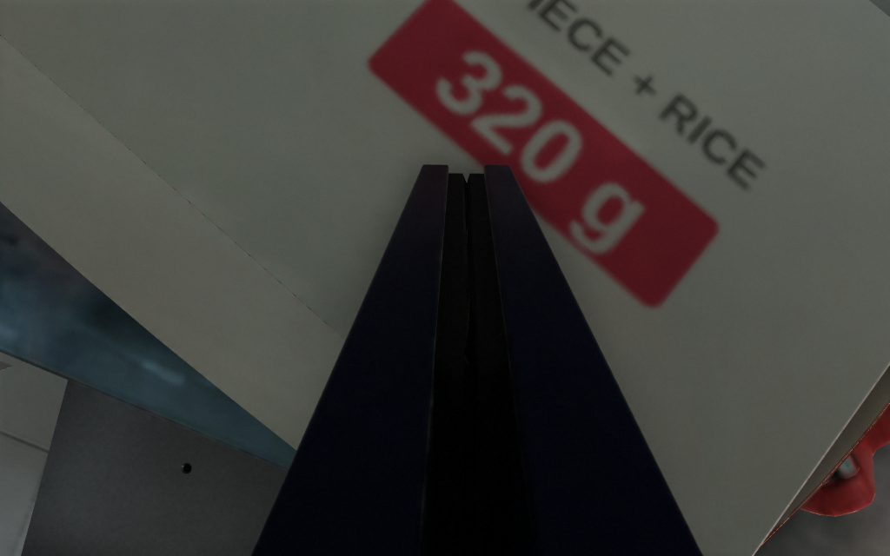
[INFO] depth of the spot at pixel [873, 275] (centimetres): 10.3
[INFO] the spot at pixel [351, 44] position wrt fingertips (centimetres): left by 1.9 / up by 2.8 / forward by 2.4
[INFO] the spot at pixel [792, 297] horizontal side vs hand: right
